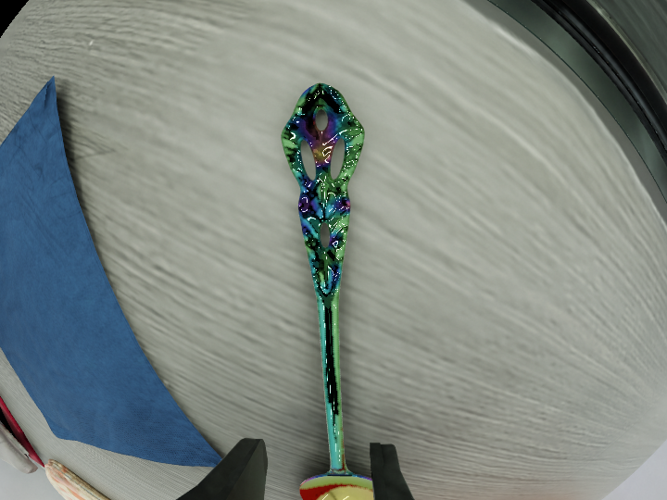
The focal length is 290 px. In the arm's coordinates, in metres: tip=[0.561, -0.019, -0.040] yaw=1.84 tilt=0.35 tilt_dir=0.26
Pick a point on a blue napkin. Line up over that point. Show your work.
Blue napkin: pixel (71, 385)
Spot straight below the gripper: (326, 415)
Offset right in the picture ≈ -0.158 m
Offset up in the picture ≈ -0.010 m, ignoring height (the point only appears above the landing spot because of the viewpoint)
Picture right, in the arm's axes = (cos(yaw), sin(yaw)) = (cos(1.84), sin(1.84)) = (-0.266, 0.964)
Picture up, in the arm's axes = (-sin(yaw), cos(yaw)) = (-0.964, -0.266)
Move = offset right × picture right + offset up × picture up = -0.158 × (-0.266, 0.964) + (-0.010) × (-0.964, -0.266) = (0.052, -0.150) m
Target = tip + move = (0.561, -0.019) + (0.052, -0.150) = (0.613, -0.169) m
Length of the move = √(0.052² + (-0.150)²) = 0.159 m
Lined up before the move (within 0.02 m)? 0.159 ≥ 0.02, so no
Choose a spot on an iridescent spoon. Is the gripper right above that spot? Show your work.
Iridescent spoon: pixel (346, 495)
Spot straight below the gripper: (326, 415)
Offset right in the picture ≈ 0.007 m
Offset up in the picture ≈ -0.068 m
Picture right, in the arm's axes = (cos(yaw), sin(yaw)) = (cos(1.84), sin(1.84)) = (-0.266, 0.964)
Picture up, in the arm's axes = (-sin(yaw), cos(yaw)) = (-0.964, -0.266)
Move = offset right × picture right + offset up × picture up = 0.007 × (-0.266, 0.964) + (-0.068) × (-0.964, -0.266) = (0.064, 0.025) m
Target = tip + move = (0.561, -0.019) + (0.064, 0.025) = (0.625, 0.006) m
Length of the move = √(0.064² + 0.025²) = 0.069 m
Lined up (within 0.02 m)? 0.069 ≥ 0.02, so no
